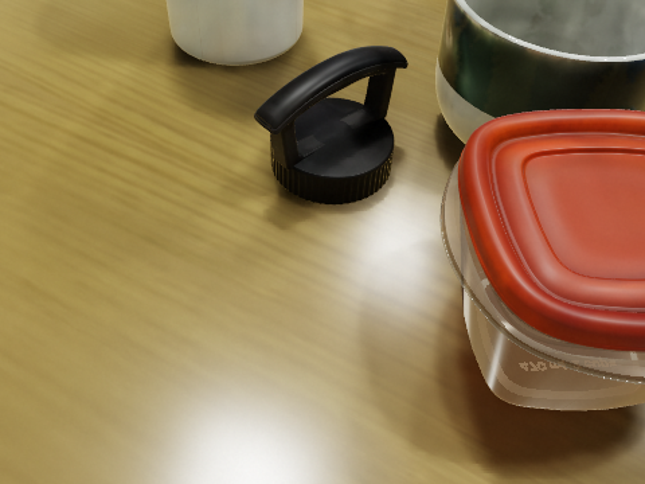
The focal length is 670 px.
The distance between the lens and the black lid seen at (308, 155) is 351 mm.
The estimated depth of the spot at pixel (104, 90) from the camera is 417 mm.
The camera depth at the spot at pixel (554, 278) is 226 mm.
The spot at pixel (235, 305) appears at a camera distance of 313 mm.
The distance between the lens and the spot at pixel (27, 183) is 361 mm.
Looking through the camera, the spot at pixel (550, 308) is about 214 mm away.
The spot at pixel (515, 187) has a depth from the camera of 254 mm.
